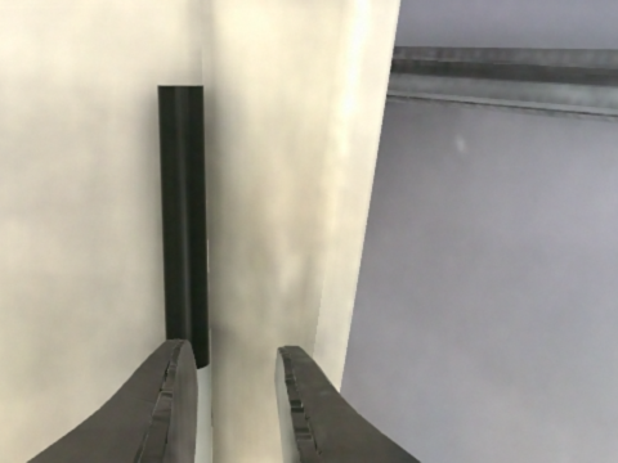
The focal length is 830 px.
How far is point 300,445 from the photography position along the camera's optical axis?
0.099 m

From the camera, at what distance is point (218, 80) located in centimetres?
16.6

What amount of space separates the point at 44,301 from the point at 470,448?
327mm

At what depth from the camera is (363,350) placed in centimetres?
49.5

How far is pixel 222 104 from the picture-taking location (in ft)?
0.545

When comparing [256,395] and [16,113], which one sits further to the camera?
[256,395]

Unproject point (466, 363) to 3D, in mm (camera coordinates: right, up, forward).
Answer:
(84, -70, 442)

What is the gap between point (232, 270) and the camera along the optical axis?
0.562ft

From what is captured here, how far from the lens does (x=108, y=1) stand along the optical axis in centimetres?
15.3

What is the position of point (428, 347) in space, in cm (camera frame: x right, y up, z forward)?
(6.6, -6.5, 46.2)

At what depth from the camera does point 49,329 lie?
153mm

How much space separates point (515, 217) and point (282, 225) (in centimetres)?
29.7

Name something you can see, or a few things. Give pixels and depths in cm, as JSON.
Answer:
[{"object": "black pen", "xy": [187, 194], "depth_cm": 16.2}]

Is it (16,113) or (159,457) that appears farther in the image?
(16,113)

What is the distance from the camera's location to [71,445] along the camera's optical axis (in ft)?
0.305

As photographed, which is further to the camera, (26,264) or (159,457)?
(26,264)

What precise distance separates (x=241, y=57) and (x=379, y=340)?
34.6cm

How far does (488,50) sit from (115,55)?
0.296m
